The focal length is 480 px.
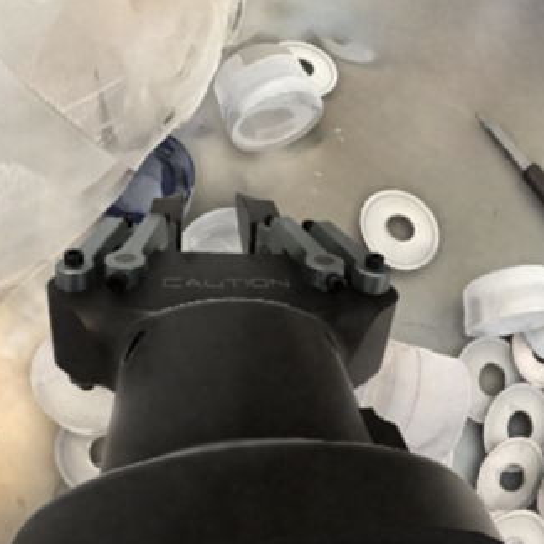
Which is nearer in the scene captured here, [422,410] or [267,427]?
[267,427]

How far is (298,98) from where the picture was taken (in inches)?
11.80

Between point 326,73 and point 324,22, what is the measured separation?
0.207 ft

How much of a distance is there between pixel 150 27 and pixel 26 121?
0.244 ft

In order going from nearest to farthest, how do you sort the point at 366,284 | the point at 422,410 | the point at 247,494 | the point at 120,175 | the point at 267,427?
the point at 247,494
the point at 267,427
the point at 366,284
the point at 422,410
the point at 120,175

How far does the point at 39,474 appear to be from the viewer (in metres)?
0.217

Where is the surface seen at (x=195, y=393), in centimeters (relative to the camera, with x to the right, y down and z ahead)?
(-1.1, 1.8, 7.0)

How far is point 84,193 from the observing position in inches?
7.94

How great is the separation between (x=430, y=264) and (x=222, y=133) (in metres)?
0.159

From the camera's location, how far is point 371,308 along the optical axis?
0.397 feet

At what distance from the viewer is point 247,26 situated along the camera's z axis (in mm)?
343

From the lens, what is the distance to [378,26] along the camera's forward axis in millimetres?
368

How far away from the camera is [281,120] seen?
12.13 inches

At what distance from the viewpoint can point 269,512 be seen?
0.040 m

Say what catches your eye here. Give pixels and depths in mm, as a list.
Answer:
- dark handled knife (543, 185): 324 mm

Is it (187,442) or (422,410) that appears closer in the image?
(187,442)

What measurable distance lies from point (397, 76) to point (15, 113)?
11.91 inches

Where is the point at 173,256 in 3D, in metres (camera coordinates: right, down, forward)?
(-0.028, -0.004, 0.138)
